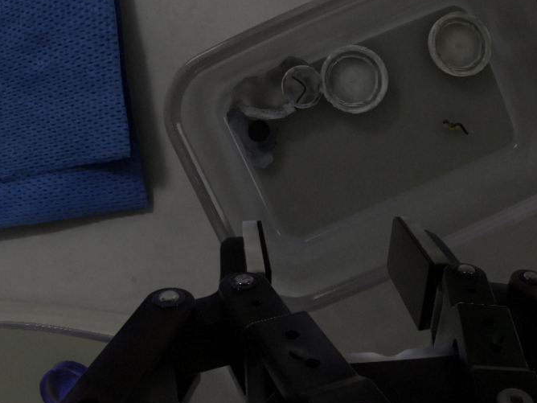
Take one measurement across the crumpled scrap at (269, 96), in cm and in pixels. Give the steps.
Real span ≈ 4.0 cm
Edge pixels: (240, 110), (319, 73)
Span in pixels = sqrt((319 - 240)^2 + (110 - 73)^2) = 87 px
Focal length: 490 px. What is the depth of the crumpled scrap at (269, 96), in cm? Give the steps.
Distance = focal length * real span / span in pixels = 490 * 4.0 / 87 = 22.5 cm
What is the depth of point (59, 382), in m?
0.290
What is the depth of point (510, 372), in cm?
7.2
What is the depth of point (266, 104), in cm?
22.5
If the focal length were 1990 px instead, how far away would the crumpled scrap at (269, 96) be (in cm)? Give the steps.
Distance = focal length * real span / span in pixels = 1990 * 4.0 / 87 = 91.5 cm
